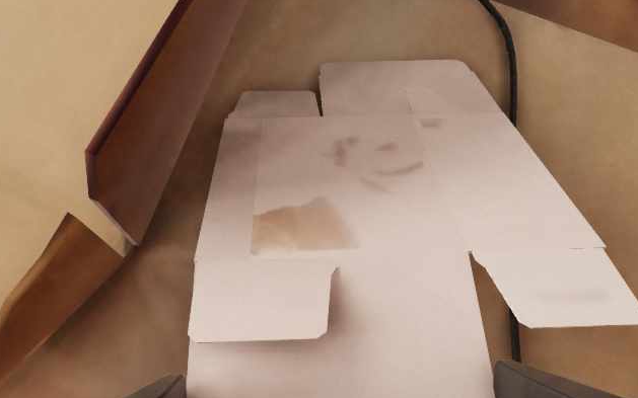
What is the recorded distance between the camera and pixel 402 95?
0.196m

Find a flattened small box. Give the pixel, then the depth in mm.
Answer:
[359, 246], 121 mm

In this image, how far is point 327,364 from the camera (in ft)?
0.344

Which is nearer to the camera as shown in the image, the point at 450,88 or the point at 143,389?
the point at 143,389

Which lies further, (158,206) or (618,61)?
(618,61)

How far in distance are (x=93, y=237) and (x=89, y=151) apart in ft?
0.123

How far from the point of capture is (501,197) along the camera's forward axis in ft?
0.456

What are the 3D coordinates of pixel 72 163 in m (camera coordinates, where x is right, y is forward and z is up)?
(-0.110, 0.179, 0.015)

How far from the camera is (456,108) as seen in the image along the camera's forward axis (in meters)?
0.187

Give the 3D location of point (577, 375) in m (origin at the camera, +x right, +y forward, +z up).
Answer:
(0.106, 0.160, -0.073)

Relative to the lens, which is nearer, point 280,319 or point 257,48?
point 280,319

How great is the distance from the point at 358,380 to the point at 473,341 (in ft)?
0.110

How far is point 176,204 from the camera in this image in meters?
0.185

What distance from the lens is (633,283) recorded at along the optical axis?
0.584 ft

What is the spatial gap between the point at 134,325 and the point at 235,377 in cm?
7.9

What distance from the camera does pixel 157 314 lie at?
16.3 centimetres

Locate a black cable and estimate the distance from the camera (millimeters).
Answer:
[513,89], 215 millimeters

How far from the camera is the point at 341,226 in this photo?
5.03 inches

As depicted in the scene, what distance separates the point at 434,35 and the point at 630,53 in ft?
0.373
